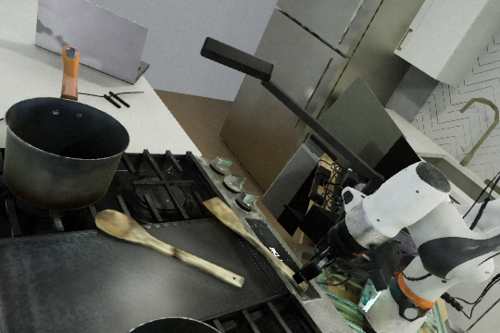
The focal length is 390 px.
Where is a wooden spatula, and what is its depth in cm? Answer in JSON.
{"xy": [236, 223], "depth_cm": 87.3}
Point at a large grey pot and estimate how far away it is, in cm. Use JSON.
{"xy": [79, 167], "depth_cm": 63.1}
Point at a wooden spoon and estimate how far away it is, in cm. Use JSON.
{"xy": [117, 223], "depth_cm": 71.6}
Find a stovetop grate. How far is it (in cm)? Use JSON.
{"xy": [274, 310], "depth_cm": 72.0}
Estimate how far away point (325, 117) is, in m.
1.948
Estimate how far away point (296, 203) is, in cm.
202.0
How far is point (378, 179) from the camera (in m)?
1.137
